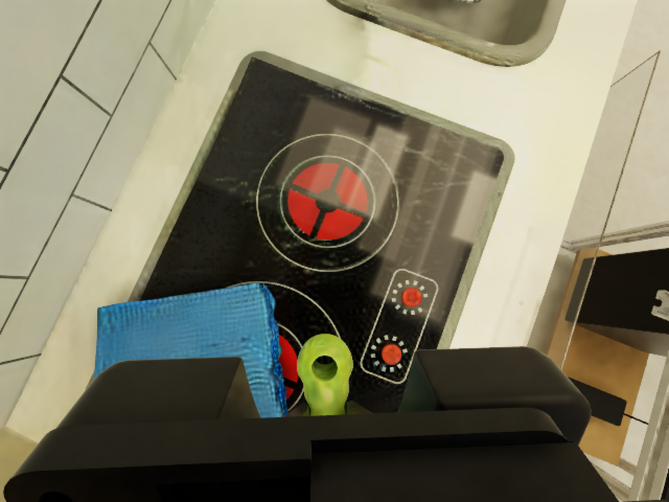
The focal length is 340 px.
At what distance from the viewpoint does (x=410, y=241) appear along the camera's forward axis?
218 mm

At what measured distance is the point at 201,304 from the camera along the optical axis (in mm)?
203

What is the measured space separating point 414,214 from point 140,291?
17.9 cm

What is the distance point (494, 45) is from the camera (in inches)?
9.18

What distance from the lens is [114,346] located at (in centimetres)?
19.9

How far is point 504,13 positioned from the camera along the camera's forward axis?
307mm

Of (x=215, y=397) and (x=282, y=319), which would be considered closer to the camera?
(x=215, y=397)

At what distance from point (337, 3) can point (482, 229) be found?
0.185 m

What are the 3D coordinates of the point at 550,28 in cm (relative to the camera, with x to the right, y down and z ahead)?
(14.9, -15.3, 23.5)

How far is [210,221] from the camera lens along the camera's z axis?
0.714 ft

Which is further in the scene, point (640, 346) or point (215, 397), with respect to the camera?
point (640, 346)

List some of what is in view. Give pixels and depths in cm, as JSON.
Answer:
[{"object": "green handled spatula", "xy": [322, 395], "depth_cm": 13.4}]

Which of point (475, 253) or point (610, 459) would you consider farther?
point (610, 459)

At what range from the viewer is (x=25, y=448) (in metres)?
0.197

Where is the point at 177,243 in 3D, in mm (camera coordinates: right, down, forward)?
(-100, -5, 216)

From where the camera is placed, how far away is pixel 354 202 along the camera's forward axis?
22.0cm

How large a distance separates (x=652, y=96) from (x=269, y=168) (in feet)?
4.162

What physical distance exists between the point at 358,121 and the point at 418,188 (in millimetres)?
60
